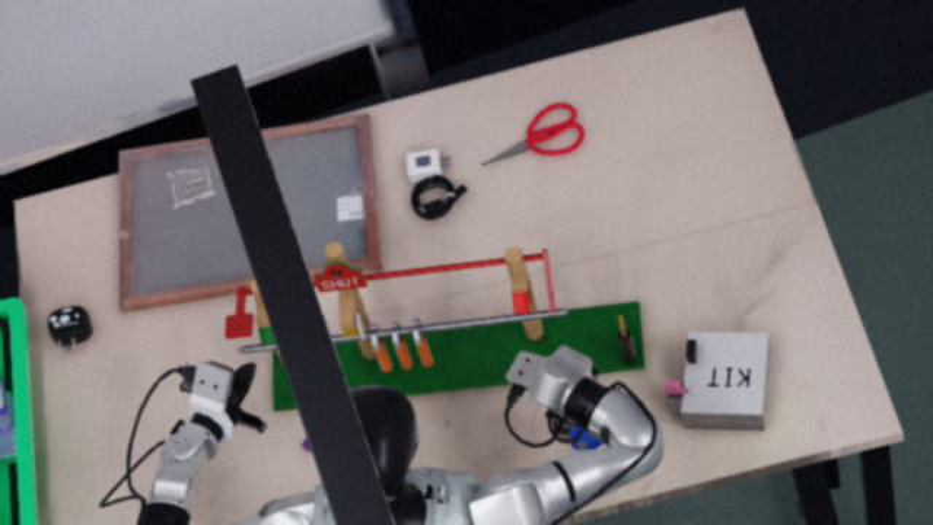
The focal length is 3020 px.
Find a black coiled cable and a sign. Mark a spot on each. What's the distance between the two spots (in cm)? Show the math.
Black coiled cable: pixel (442, 210), depth ≈ 437.5 cm
Sign: pixel (357, 274), depth ≈ 405.3 cm
Offset in the image plane ≈ 14.4 cm
Depth offset = 437.5 − 405.3 = 32.2 cm
Total distance = √(offset in the image plane² + depth offset²) = √(14.4² + 32.2²) = 35.3 cm
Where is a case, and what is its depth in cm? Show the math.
Pixel: (704, 394)
Edge pixels: (716, 430), (719, 332)
Apparent size = √((719 − 716)² + (430 − 332)²) = 98 px
True size ≈ 13.5 cm
Depth = focal length × true size / apparent size = 3020 × 13.5 / 98 = 416.0 cm
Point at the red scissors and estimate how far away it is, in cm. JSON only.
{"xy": [559, 127], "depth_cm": 442.9}
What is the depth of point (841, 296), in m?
4.209
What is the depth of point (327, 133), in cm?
448.4
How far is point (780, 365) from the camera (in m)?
4.167
